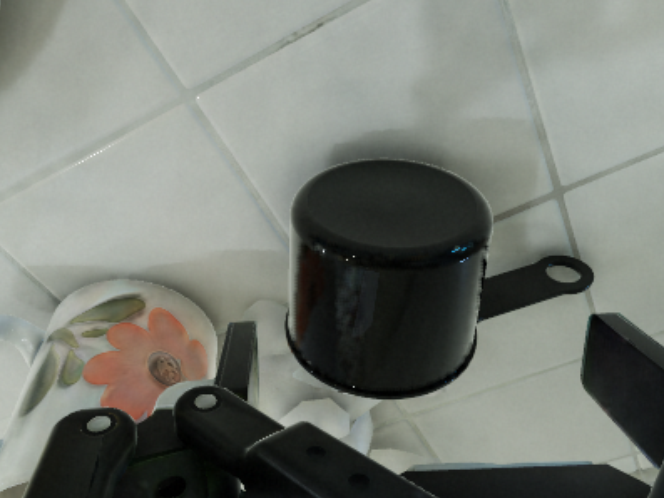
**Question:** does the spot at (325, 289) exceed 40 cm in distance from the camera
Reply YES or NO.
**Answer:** NO

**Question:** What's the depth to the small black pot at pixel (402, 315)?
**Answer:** ~19.7 cm

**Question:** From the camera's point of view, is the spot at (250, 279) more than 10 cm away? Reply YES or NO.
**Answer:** YES

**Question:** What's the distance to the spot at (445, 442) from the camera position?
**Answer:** ~37.1 cm

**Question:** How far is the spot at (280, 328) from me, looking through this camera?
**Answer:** ~28.9 cm

